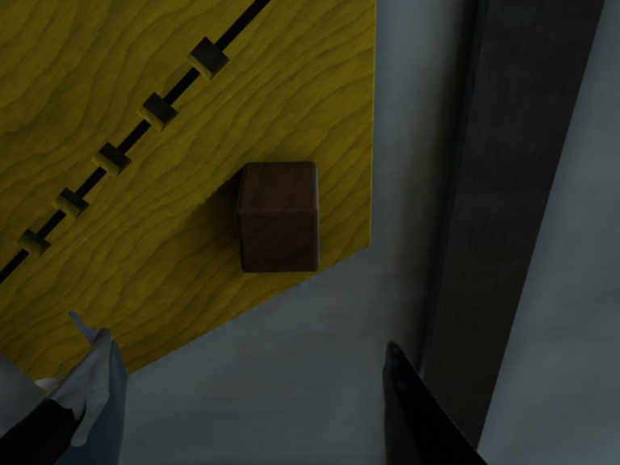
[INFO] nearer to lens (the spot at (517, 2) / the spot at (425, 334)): spot at (517, 2)
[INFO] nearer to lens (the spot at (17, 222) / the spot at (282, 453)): spot at (17, 222)
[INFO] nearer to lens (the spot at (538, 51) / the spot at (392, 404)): spot at (392, 404)
